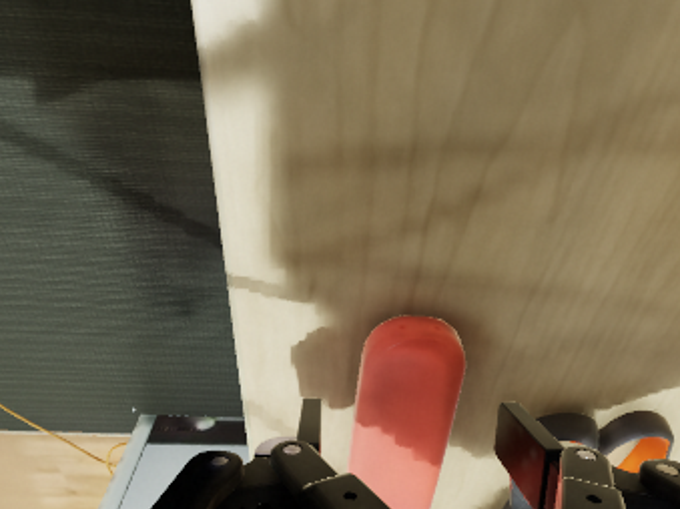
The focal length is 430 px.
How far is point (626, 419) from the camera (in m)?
0.185
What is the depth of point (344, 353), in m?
0.167
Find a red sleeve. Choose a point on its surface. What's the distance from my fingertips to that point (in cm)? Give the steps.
Where the fingertips would meet: at (407, 419), depth ≈ 16.8 cm
Red sleeve: at (414, 393), depth ≈ 15.6 cm
Ahead = object depth - fingertip depth = 15.6 - 16.8 = -1.2 cm
Right of the fingertips ≈ 0.1 cm
Down from the fingertips ≈ -1.2 cm
Distance = √(ahead² + right² + down²) = √((-1.2)² + 0.1² + (-1.2)²) = 1.7 cm
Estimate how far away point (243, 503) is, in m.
0.106
